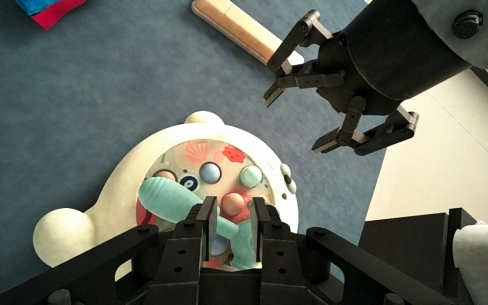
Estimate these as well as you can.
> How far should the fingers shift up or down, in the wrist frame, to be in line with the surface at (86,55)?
126 mm up
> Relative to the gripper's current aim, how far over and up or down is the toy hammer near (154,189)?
63 mm to the left, then 3 mm up
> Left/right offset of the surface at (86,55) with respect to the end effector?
175 mm to the left
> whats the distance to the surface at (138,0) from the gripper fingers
approx. 346 mm
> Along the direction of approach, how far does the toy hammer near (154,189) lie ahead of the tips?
approx. 42 mm
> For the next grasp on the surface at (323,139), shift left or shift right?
right
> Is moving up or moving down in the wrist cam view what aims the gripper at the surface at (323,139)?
up
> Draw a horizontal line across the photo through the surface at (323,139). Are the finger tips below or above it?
below
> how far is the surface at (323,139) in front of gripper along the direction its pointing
approx. 139 mm
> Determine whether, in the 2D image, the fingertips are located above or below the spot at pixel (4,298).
above
